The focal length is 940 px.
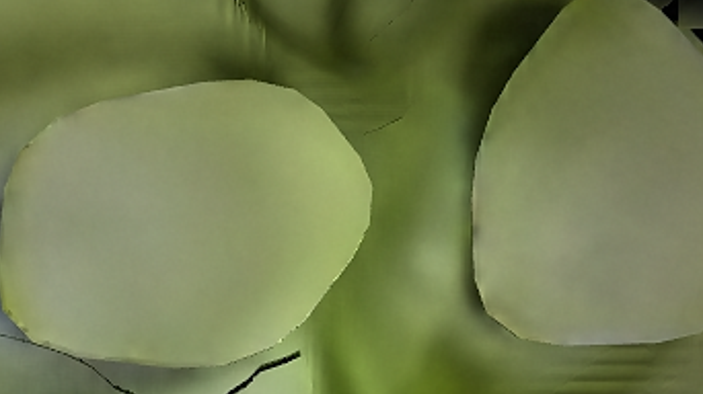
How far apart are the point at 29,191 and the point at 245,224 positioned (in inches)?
0.78

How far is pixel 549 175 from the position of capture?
4.10 inches

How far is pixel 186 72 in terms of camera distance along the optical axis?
0.337ft

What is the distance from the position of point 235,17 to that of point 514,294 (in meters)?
0.04

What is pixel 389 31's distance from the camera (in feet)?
0.39

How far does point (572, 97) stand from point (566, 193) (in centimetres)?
1.1

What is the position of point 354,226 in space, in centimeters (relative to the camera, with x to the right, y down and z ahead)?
(0.0, 0.3, 9.3)

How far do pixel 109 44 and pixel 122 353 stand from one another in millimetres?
31

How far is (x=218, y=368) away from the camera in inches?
3.61

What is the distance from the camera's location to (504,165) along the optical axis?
104mm

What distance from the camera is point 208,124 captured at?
95 millimetres

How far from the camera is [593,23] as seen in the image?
106mm

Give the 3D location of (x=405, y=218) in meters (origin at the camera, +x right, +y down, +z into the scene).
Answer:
(0.006, 0.002, 0.106)

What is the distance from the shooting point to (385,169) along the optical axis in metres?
0.11

